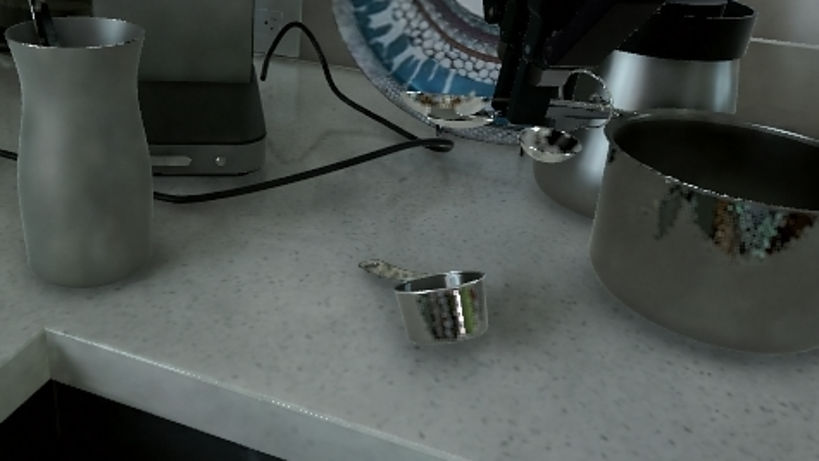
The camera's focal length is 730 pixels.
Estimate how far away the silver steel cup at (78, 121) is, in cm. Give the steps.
Real span ≈ 17.6 cm
Opposite edges: (73, 17), (88, 288)
Span in pixels = √((88 - 73)² + (288 - 17)²) = 271 px
Distance = focal length · real span / span in pixels = 730 · 17.6 / 271 = 47.4 cm
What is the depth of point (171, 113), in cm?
67.7
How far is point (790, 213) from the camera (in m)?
0.396
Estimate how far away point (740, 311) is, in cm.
42.4
